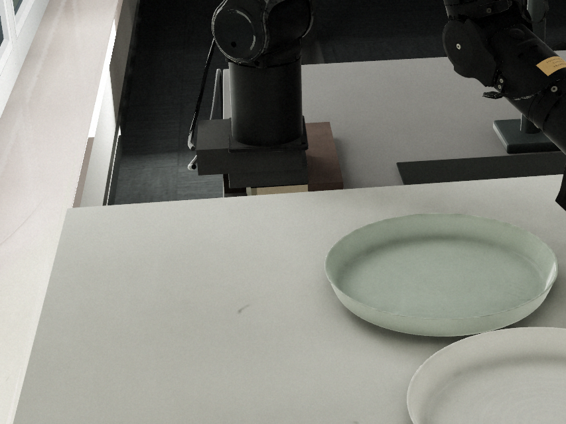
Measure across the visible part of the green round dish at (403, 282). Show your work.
True size ≈ 18.3 cm
Edge pixels: (325, 274), (557, 274)
Size in pixels = 557 - 325 = 232 px
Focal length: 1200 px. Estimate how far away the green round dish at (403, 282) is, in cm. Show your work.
Distance from the camera = focal length * true size / size in pixels = 1200 * 18.3 / 232 = 94.7 cm
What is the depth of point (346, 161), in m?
1.317
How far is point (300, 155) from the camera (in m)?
1.204
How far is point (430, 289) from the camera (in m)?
0.954
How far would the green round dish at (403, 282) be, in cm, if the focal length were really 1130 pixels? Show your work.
Distance from the camera = focal length * true size / size in pixels = 1130 * 18.3 / 232 = 89.1 cm
